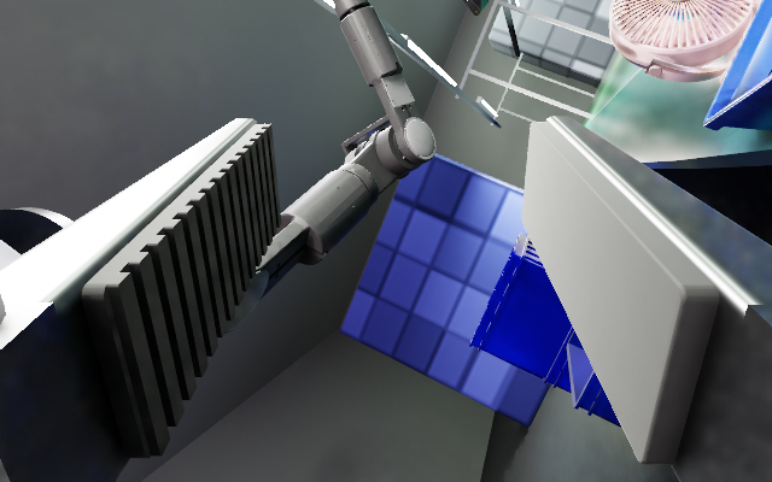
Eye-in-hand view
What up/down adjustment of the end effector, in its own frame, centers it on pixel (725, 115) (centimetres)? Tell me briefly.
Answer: The gripper should go 6.3 cm down.
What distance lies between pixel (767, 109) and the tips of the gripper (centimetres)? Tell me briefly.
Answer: About 43.4 cm from pixel (767, 109).
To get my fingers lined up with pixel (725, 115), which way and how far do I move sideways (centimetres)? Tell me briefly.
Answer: 26.0 cm right or so.
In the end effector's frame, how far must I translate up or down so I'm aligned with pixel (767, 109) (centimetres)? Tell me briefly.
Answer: You'd move 5.4 cm down.
